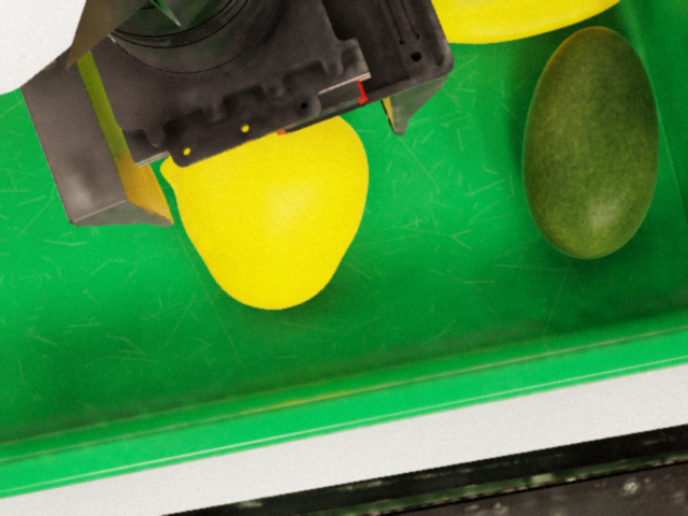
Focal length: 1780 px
Q1. Depth difference? the surface at column 214, row 241 vs. the surface at column 138, row 25.
A1. 8.5 inches.

Q2. What is the direct line distance between the surface at column 288, row 238 and the avocado @ column 565, row 167?
A2. 4.6 inches.

Q3. Estimate the camera's range to the avocado @ column 565, row 167.
A3. 28.1 inches.

Q4. Give an estimate of the distance between the surface at column 214, row 241 and the surface at column 127, row 458.
A4. 3.7 inches.

Q5. From the camera, how far is the surface at column 258, row 87?
A5. 22.1 inches.

